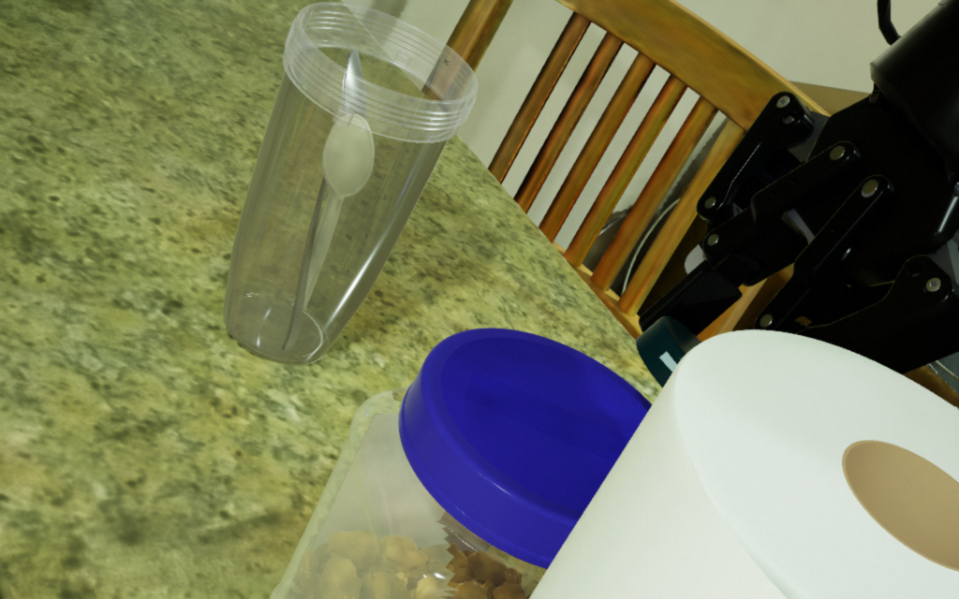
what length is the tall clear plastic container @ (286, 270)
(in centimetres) 20.1 centimeters.
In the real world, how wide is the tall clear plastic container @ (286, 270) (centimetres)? 8.7 centimeters.
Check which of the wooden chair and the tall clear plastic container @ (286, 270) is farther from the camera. The wooden chair.
